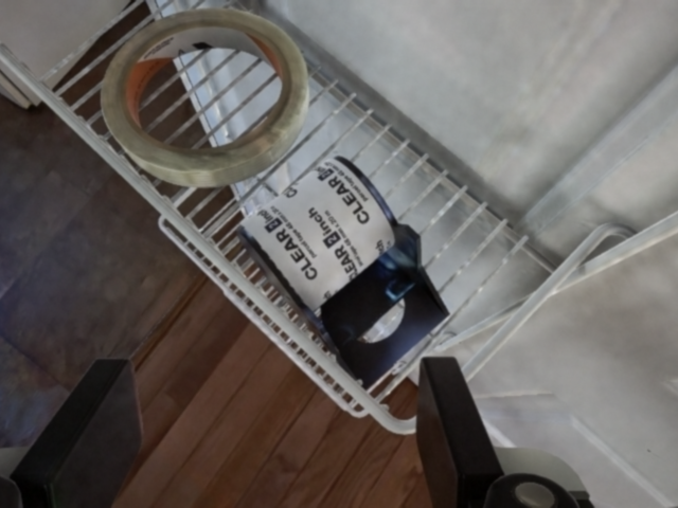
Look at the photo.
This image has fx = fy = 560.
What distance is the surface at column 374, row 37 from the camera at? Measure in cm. 25.8 centimeters
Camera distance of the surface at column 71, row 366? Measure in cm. 100.9 centimeters
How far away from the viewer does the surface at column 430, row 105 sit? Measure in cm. 26.7 centimeters
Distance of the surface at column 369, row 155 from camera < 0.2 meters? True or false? false
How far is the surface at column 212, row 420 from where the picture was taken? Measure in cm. 99.1 centimeters
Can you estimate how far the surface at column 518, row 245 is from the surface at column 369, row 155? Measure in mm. 120 millimeters
